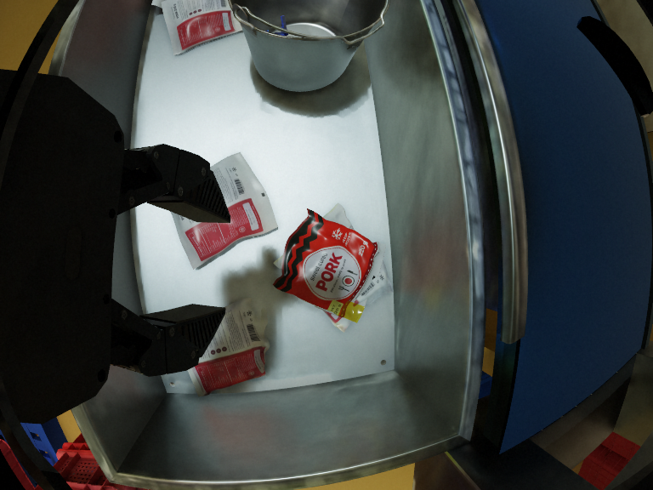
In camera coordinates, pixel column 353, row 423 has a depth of thirty-seven centimetres.
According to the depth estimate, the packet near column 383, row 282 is forty-nine centimetres from the camera.
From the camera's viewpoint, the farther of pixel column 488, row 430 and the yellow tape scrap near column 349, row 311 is the yellow tape scrap near column 349, row 311.
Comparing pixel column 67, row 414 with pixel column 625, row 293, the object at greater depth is pixel column 67, row 414.
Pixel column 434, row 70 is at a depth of twenty-nine centimetres.
